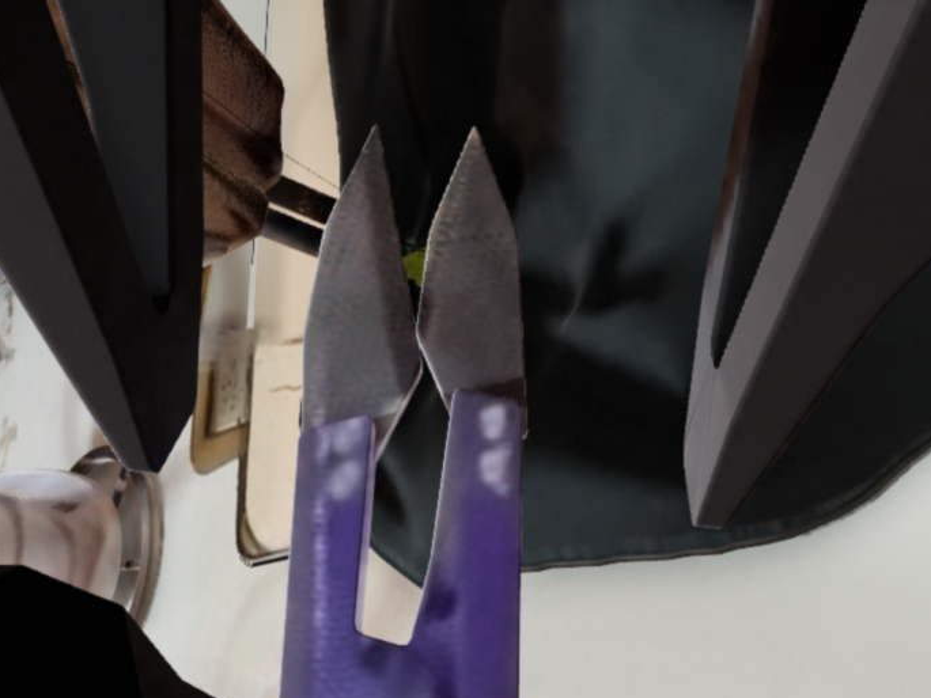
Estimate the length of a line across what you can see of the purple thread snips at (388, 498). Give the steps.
Actual span ≈ 2.5 cm
Opposite edges: (293, 502), (521, 493)
Span in the image = √((521 - 293)² + (502 - 493)²) = 228 px
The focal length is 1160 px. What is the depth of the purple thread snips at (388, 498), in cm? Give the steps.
Distance = focal length · actual span / span in the image = 1160 · 2.5 / 228 = 12.7 cm
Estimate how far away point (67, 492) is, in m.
0.38
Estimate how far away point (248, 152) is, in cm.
23.9
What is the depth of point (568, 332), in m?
0.25
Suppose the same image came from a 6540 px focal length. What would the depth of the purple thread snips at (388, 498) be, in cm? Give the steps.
Distance = focal length · actual span / span in the image = 6540 · 2.5 / 228 = 71.7 cm
